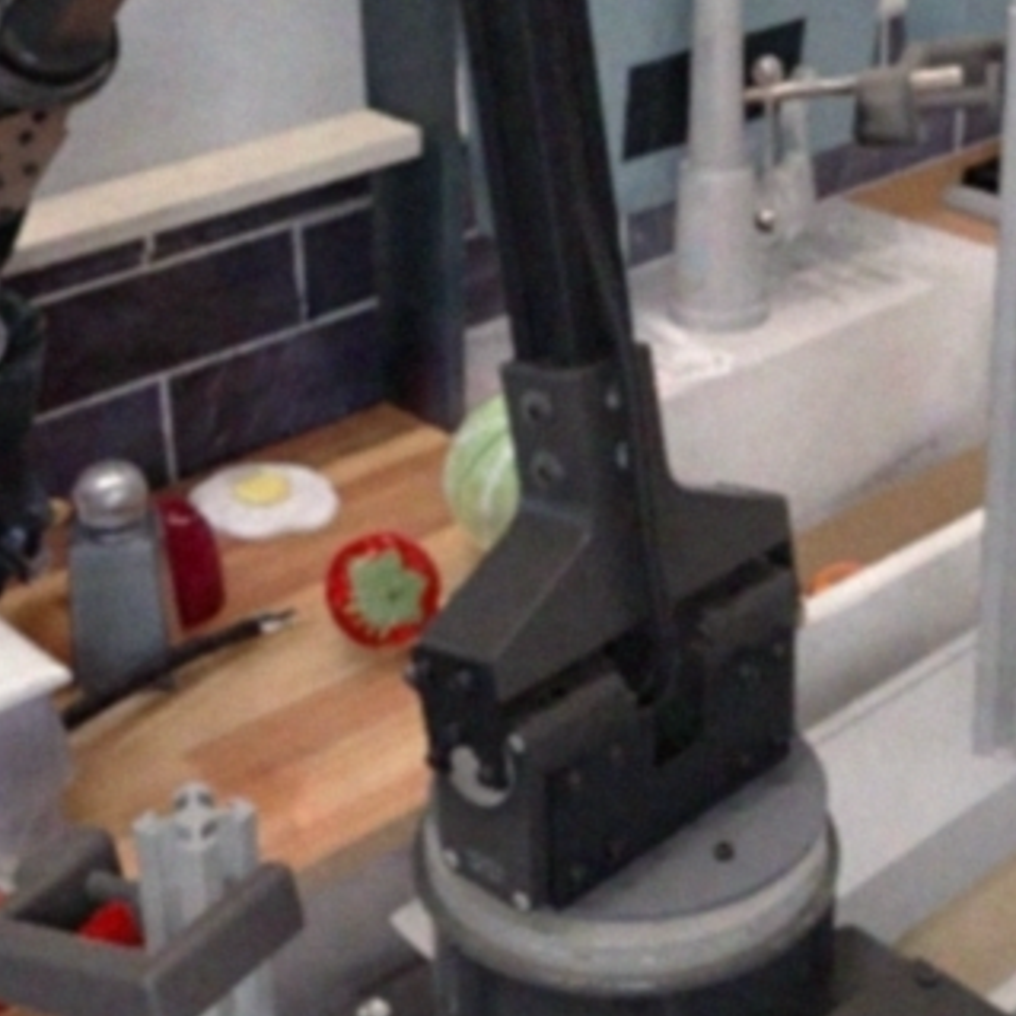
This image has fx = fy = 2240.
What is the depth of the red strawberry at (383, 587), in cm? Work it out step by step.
Physical size ~ 4.0 cm
Opposite edges: (383, 531), (383, 649)
Apparent size = 649 - 531 = 118 px
Depth = focal length * physical size / apparent size = 2240 * 4.0 / 118 = 75.9 cm
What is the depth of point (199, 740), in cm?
73.5
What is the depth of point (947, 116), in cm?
125.4
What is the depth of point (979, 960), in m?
0.653
